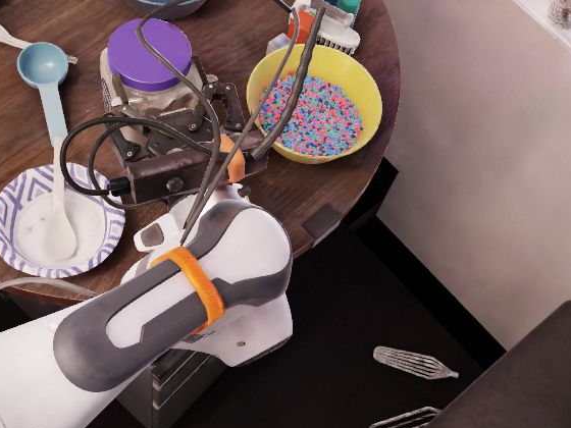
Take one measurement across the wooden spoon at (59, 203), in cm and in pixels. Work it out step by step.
Physical size ≈ 14.7 cm
Edge pixels: (59, 136), (59, 259)
Apparent size = 259 − 136 = 123 px
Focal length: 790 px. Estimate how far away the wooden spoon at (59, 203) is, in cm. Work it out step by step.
Distance = focal length × physical size ÷ apparent size = 790 × 14.7 ÷ 123 = 94.4 cm
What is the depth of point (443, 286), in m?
2.308
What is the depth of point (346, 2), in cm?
110.0
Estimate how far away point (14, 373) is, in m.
0.536
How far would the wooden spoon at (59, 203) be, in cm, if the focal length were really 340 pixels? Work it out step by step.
Distance = focal length × physical size ÷ apparent size = 340 × 14.7 ÷ 123 = 40.6 cm
